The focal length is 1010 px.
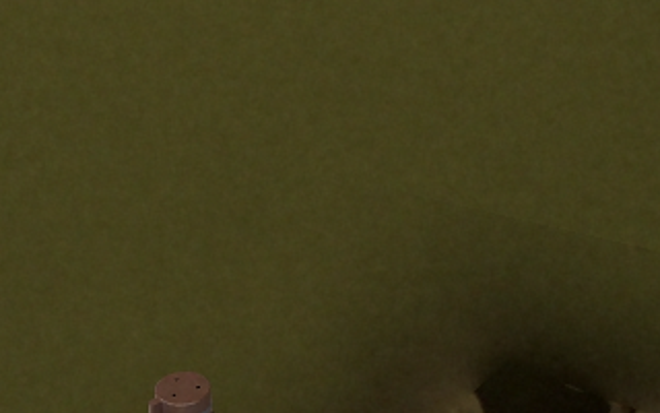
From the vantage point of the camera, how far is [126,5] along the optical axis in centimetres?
114.7

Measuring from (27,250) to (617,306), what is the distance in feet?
2.389

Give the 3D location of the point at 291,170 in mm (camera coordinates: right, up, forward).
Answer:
(-41, 39, 1100)

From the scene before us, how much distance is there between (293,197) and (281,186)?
18 millimetres

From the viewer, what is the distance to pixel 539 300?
3.318 feet

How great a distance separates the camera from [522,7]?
0.963 m

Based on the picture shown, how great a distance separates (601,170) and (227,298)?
1.482 ft

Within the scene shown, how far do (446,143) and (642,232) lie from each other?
210 mm

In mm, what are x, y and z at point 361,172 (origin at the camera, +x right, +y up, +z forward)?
(34, 36, 1066)

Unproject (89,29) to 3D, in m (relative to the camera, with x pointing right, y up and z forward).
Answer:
(-0.277, 0.203, 1.174)

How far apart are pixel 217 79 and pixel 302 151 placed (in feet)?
0.414

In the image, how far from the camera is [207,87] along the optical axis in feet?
3.688

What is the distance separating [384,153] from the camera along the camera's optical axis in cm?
105.1

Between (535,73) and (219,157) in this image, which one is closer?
(535,73)

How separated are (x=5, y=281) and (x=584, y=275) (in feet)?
2.433

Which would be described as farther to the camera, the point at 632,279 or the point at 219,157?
the point at 219,157

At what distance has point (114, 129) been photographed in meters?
1.187

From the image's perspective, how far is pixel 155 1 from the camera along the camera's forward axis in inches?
44.50

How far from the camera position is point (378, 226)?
1070mm

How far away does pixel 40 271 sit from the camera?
4.191 feet
